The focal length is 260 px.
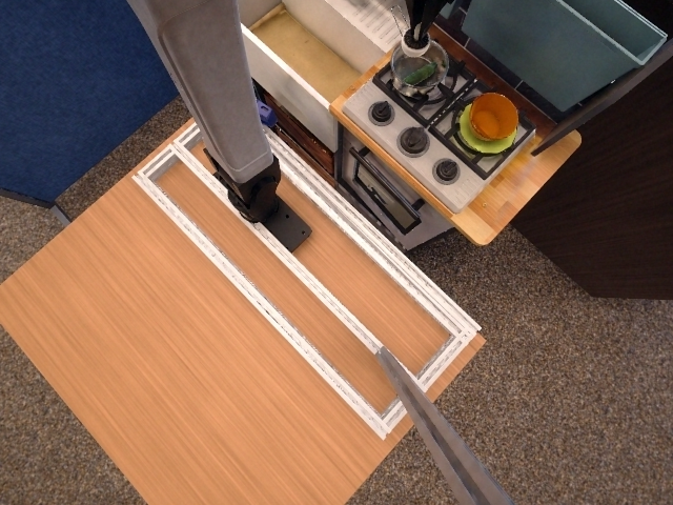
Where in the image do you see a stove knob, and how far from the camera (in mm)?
[409, 143], 440 mm

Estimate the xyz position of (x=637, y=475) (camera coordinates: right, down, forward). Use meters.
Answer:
(1.030, 0.761, 0.877)

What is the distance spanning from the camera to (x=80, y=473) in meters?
0.880

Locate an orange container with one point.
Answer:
[502, 112]

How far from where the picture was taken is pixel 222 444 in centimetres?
40.8

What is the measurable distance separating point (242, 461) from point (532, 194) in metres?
0.665

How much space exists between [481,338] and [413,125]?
1.277 ft

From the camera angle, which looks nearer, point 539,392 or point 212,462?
point 212,462

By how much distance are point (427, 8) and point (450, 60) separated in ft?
0.556

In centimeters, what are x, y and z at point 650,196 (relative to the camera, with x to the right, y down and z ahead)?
(71.1, -12.7, 58.1)

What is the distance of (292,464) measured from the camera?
0.403m

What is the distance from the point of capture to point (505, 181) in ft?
1.524

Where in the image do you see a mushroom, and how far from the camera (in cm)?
[411,47], 39.9 cm

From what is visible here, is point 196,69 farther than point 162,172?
No

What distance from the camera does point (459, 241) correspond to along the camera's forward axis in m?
0.988

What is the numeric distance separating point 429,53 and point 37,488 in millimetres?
1708

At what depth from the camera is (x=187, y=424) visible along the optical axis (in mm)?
412

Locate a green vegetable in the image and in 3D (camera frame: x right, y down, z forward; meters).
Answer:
[413,79], at (0.131, -0.293, 0.435)

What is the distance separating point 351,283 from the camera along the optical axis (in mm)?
441

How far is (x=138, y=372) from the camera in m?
0.422

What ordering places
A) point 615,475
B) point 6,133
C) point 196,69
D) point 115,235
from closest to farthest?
1. point 196,69
2. point 115,235
3. point 6,133
4. point 615,475
